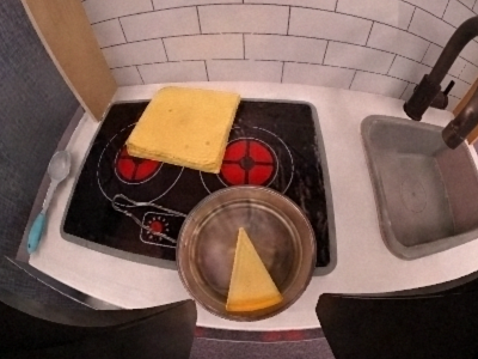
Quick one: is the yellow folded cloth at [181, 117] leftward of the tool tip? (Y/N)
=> Y.
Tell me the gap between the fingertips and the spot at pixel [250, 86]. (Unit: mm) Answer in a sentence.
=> The spot at pixel [250, 86] is located 249 mm from the end effector's fingertips.
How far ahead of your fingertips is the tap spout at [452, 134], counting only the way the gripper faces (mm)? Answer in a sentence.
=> The axial distance from the jaws to the tap spout at [452, 134] is 58 mm.
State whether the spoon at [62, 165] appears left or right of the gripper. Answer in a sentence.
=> In the photo, the spoon at [62, 165] is found to the left of the gripper.
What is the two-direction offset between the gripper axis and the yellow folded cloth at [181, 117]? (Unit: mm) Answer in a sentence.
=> Move the gripper 69 mm to the left and 77 mm up.
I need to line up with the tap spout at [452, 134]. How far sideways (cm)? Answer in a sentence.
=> The side-to-side move that centers the gripper on the tap spout at [452, 134] is 18.3 cm to the right.
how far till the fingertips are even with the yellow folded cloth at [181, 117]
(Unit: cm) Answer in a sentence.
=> Projected onto the approach axis, the distance from the fingertips to the yellow folded cloth at [181, 117] comes to 17.1 cm.
